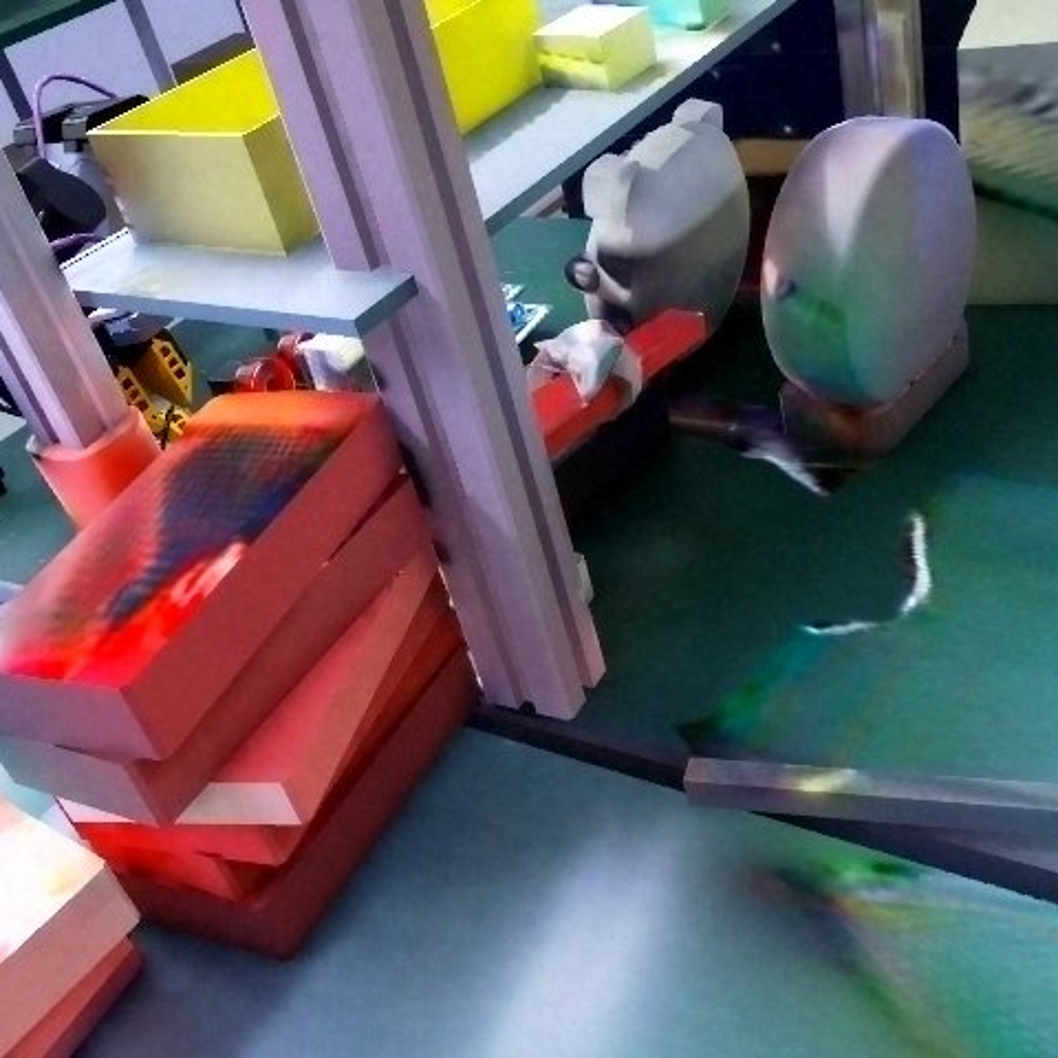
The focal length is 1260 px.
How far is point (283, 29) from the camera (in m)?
0.644
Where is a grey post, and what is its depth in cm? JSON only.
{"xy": [395, 91], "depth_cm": 65.1}
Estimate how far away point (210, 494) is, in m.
0.724
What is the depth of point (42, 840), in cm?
71.0
